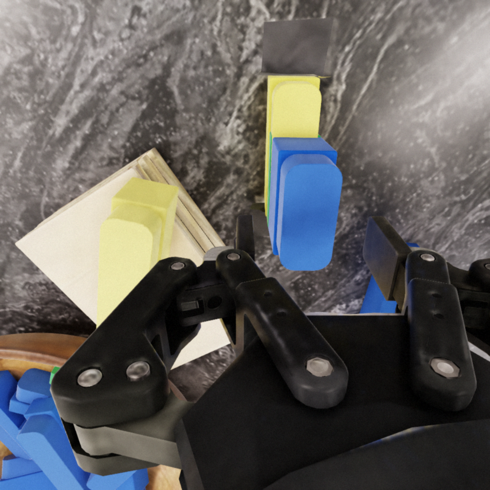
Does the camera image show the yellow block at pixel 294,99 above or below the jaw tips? Above
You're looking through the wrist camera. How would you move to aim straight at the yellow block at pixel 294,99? 0.002 metres to the left / 0.051 metres up
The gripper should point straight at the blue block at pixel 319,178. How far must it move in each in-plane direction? 0.007 metres to the right / 0.021 metres up
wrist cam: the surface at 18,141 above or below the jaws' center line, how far 0.013 metres up
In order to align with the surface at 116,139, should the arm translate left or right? Left
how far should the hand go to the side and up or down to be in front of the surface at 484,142 0.153 metres to the right / 0.015 metres up
